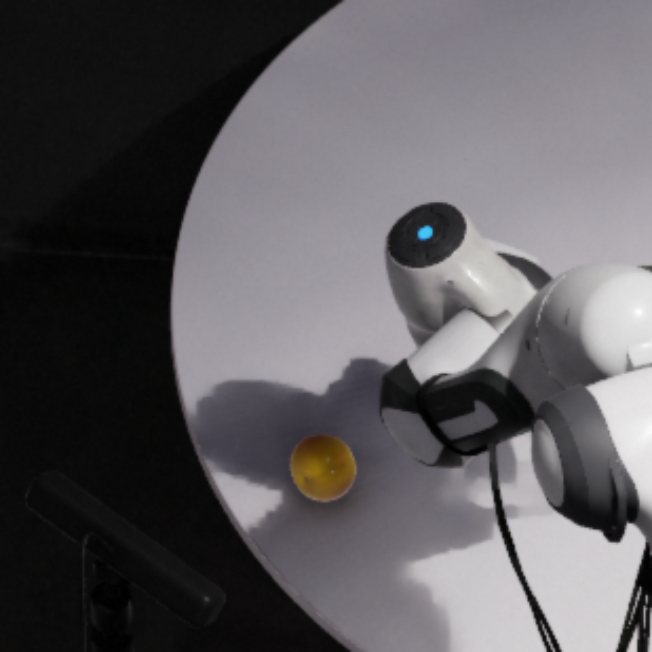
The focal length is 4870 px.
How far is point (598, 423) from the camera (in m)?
3.643
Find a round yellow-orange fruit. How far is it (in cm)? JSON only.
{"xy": [315, 458], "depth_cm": 438.8}
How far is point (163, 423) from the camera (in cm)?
536.2
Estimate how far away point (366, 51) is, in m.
4.723
